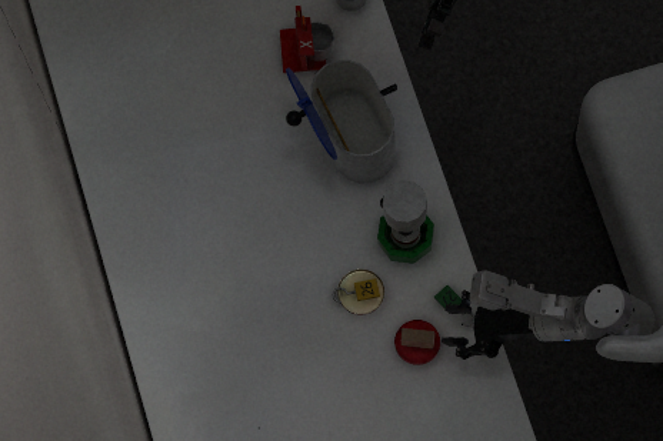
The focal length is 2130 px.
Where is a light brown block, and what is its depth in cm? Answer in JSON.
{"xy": [417, 337], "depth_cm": 292.4}
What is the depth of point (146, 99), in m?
3.128
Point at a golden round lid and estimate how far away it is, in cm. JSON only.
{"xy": [357, 276], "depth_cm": 300.4}
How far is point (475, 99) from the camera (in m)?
3.863
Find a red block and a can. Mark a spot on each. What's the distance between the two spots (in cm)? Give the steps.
Red block: pixel (307, 47), depth ≈ 303.2 cm
Can: pixel (356, 146), depth ≈ 306.6 cm
Offset across the image ≈ 15.8 cm
Depth offset = 306.6 - 303.2 = 3.4 cm
Distance = sqrt(offset across the image^2 + depth offset^2) = sqrt(15.8^2 + 3.4^2) = 16.2 cm
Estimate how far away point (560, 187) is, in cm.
379.1
